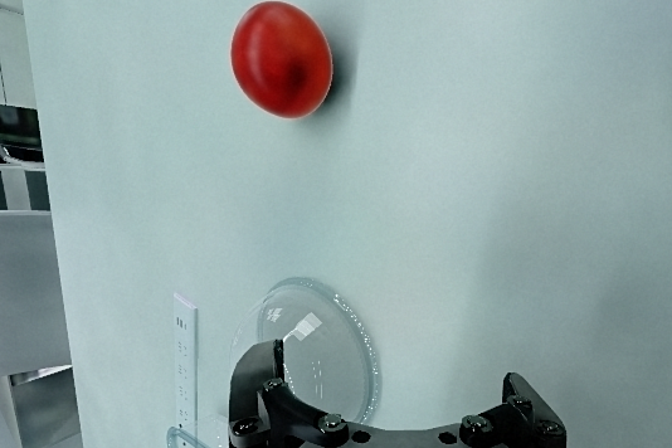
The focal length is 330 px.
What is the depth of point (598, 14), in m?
0.172
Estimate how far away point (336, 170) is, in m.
0.285
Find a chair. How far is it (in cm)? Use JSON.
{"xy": [13, 310], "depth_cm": 82.8}
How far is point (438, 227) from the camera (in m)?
0.241
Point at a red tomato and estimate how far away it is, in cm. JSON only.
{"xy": [267, 58], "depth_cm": 22.4}
